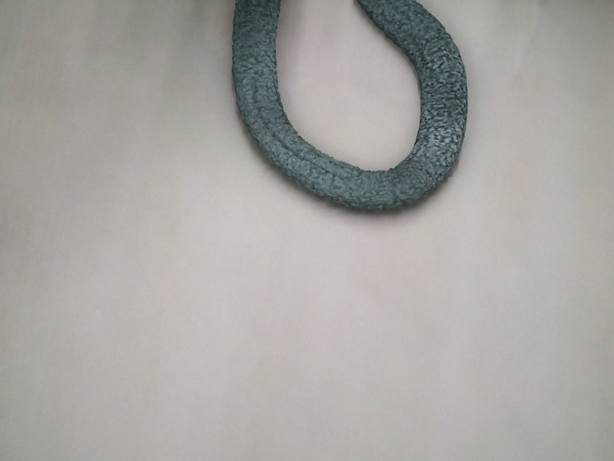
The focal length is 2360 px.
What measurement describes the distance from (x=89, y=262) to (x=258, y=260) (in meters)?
0.113

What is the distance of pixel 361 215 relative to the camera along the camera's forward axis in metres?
1.592

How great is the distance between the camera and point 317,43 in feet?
5.438

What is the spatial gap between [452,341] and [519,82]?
209 millimetres

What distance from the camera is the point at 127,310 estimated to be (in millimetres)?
1553

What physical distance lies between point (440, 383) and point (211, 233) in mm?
187

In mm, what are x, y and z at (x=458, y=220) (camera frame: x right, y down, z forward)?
(102, -7, 1592)

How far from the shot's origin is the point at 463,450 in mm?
1511

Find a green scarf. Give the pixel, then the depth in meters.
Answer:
(423,168), 1.585 meters

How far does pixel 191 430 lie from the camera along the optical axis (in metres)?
1.513

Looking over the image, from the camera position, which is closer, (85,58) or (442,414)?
(442,414)

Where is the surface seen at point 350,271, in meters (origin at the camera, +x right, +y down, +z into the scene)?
(0.029, 0.027, 1.571)

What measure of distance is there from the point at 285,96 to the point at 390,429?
0.260 meters

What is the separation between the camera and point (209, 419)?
151.7cm

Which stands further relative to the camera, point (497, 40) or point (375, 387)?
point (497, 40)

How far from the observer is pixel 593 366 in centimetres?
154.2

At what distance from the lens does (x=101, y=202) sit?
1591 mm
